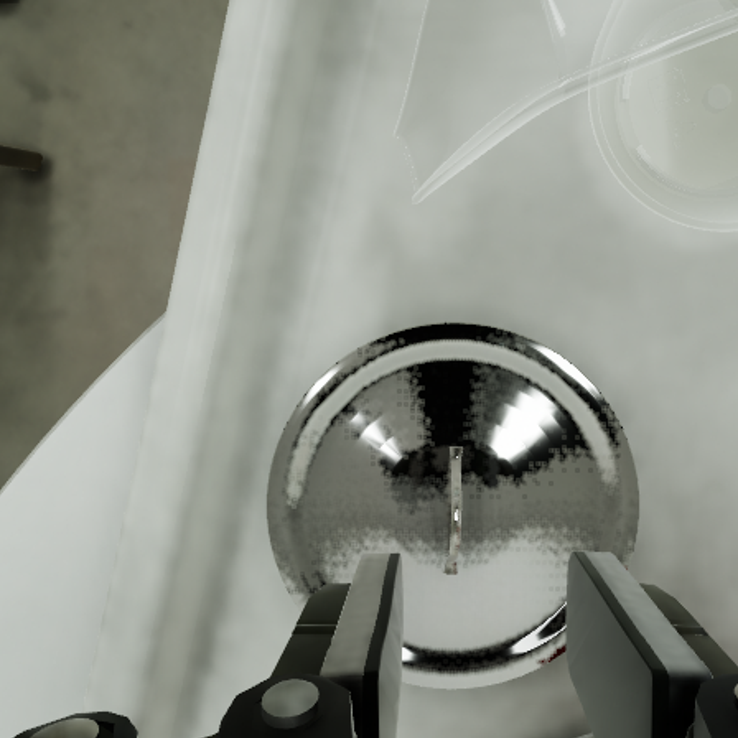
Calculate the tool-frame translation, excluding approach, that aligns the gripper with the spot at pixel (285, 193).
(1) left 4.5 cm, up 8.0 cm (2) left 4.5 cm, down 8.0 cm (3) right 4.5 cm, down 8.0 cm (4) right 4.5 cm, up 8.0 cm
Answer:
1
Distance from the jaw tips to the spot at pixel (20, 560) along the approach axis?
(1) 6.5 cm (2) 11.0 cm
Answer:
1
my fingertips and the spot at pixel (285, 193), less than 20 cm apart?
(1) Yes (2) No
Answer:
1
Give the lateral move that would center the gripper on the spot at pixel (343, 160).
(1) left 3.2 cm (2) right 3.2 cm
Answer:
1
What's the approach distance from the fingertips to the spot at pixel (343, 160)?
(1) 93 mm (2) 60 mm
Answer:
2
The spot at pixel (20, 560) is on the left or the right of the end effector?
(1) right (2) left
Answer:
2
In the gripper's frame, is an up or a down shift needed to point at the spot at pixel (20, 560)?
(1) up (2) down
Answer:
2
